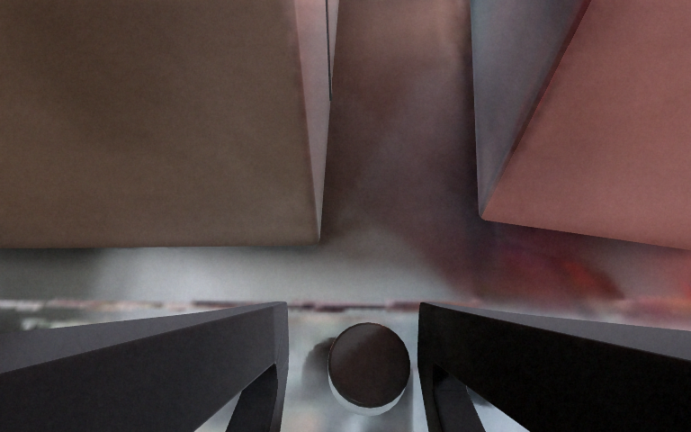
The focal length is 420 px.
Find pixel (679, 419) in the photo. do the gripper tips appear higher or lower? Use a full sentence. In the photo, the gripper tips appear higher than pixel (679, 419).
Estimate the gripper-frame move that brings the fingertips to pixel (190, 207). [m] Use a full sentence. The TCP reaches pixel (190, 207) after a tool-frame translation of 0.036 metres to the left, 0.025 metres up and 0.011 metres forward.
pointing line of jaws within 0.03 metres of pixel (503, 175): No
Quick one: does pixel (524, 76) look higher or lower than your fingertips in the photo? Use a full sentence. Pixel (524, 76) is higher in the photo.
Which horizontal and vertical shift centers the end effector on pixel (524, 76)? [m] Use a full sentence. Getting the TCP in line with pixel (524, 76) takes 0.036 metres to the right and 0.052 metres up.
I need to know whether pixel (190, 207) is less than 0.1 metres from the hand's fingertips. Yes
